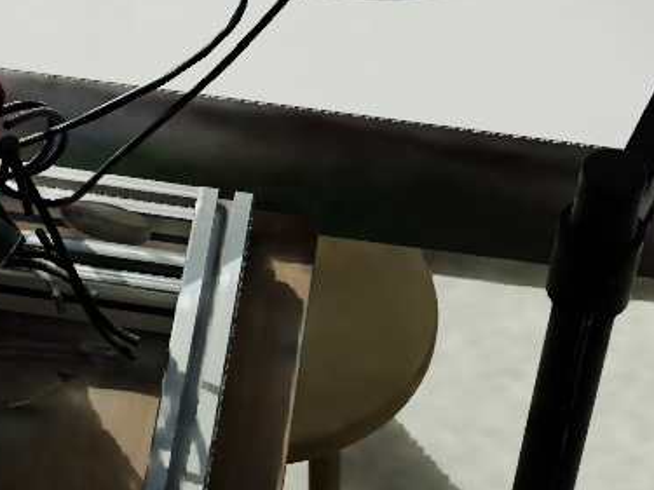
Q1. The surface at column 35, row 349 is how far from the camera in meters?
A1. Estimated at 2.14 meters.

Q2. Tell me if the surface at column 7, row 354 is nearer to the camera than 0.9 meters.
A2. nope

Q3. What's the z-distance of the surface at column 344, row 56 from the camera in meters?
A3. The depth is 2.28 meters.

Q4. Guess how far the surface at column 163, row 138 is from the lens. In meters, please.
A4. Depth: 2.26 meters.

